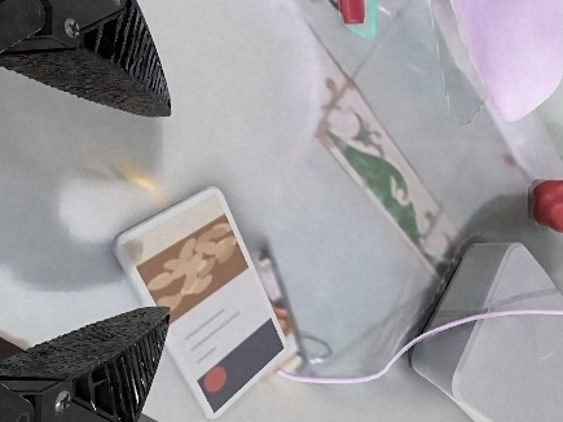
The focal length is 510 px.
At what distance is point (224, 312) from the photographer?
405mm

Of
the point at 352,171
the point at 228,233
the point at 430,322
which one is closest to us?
the point at 228,233

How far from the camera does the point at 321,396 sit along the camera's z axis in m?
0.480

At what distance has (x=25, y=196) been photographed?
32.5cm

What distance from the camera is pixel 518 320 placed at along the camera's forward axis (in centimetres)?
53.7

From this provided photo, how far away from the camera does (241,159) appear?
41.1cm

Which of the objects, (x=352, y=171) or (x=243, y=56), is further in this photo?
(x=352, y=171)

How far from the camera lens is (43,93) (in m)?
0.325

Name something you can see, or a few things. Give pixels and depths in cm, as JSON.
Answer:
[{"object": "red lighter", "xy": [350, 7], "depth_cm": 44.8}, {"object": "mobile phone", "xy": [197, 253], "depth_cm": 38.6}]

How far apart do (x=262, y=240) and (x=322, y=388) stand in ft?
0.518

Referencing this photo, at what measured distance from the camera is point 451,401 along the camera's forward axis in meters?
0.609

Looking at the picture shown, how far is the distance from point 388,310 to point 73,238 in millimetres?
320

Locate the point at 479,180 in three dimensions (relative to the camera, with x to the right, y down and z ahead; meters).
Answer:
(0.260, -0.041, 0.623)

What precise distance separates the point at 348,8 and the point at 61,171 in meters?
0.280

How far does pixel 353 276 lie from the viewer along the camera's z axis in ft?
1.626

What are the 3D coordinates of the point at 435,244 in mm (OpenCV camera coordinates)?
(183, 36, 573)

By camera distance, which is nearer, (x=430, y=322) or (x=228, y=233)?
(x=228, y=233)

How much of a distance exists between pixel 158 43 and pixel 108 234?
13.7 cm
